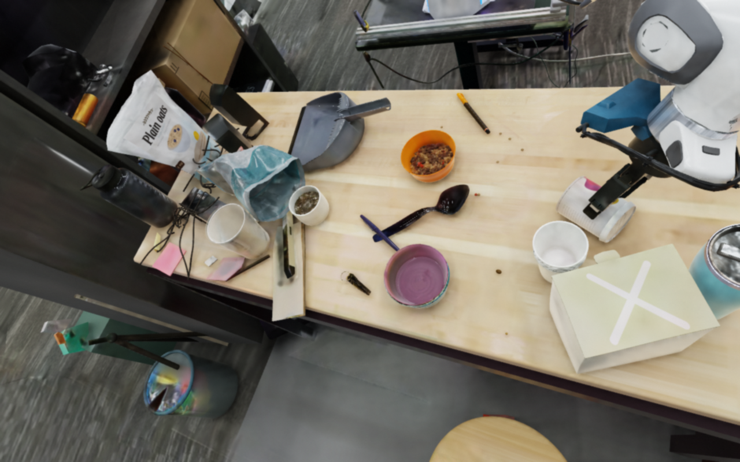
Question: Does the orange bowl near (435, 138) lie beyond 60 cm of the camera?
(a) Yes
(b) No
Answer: (a) Yes

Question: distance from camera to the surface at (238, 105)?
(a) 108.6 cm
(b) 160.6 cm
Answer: (a) 108.6 cm

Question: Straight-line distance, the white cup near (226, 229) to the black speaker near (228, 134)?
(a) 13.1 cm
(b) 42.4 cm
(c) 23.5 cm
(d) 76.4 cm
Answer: (c) 23.5 cm

